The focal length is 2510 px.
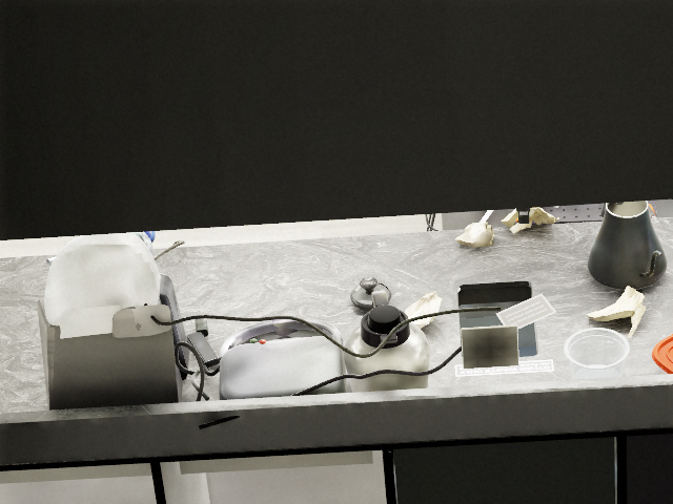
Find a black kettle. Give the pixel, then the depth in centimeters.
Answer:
(641, 258), 477.6 centimeters

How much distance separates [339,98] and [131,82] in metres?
0.34

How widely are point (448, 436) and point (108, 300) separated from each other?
2.153 feet

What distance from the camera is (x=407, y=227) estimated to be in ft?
21.28

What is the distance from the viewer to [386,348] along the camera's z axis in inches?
177.73

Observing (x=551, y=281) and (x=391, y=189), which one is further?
(x=551, y=281)

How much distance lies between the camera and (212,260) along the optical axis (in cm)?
498.7

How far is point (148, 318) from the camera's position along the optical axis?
4.40 m

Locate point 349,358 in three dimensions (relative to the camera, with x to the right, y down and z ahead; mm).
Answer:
(24, 193, 4545)

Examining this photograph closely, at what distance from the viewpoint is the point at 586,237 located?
495.6 centimetres

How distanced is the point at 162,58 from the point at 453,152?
506 mm

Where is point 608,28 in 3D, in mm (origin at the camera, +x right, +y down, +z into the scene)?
(431, -355, 3985)

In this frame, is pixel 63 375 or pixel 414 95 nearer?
pixel 414 95

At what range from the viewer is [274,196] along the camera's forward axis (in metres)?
4.18

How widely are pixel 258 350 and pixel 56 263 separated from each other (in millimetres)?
404

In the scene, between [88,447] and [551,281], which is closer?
[88,447]

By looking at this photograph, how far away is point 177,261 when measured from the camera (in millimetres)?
4993

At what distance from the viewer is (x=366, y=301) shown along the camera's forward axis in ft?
15.78
